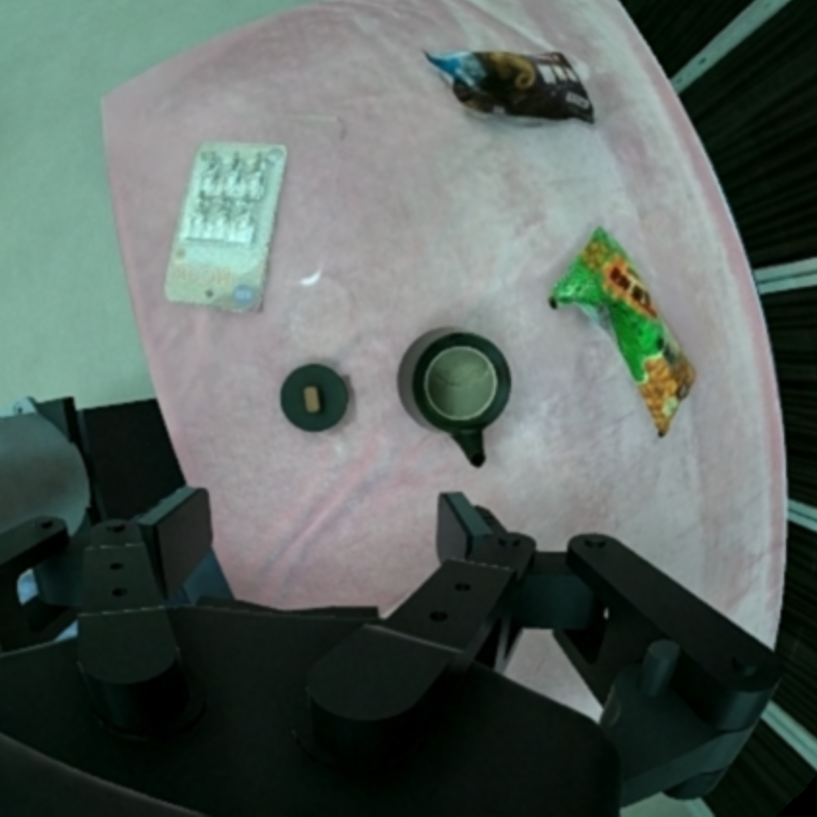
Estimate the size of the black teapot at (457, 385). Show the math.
Actual span ≈ 9.5 cm
Opposite edges: (408, 348), (498, 416)
Apparent span = √((498 − 408)² + (416 − 348)²) = 113 px
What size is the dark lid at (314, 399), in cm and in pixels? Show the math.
Actual span ≈ 6.0 cm
Opposite edges: (314, 363), (314, 431)
Apparent span = 431 − 363 = 68 px
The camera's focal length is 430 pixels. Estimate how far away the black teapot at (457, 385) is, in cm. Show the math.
Depth = focal length × actual span / apparent span = 430 × 9.5 / 113 = 36.2 cm
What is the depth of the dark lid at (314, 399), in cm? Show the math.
Depth = focal length × actual span / apparent span = 430 × 6.0 / 68 = 37.9 cm
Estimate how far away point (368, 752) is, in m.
0.028
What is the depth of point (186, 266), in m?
0.391
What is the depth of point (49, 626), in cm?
6.3
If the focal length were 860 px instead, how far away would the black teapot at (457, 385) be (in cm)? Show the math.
Depth = focal length × actual span / apparent span = 860 × 9.5 / 113 = 72.3 cm
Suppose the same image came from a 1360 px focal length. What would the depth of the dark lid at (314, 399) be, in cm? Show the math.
Depth = focal length × actual span / apparent span = 1360 × 6.0 / 68 = 120.0 cm
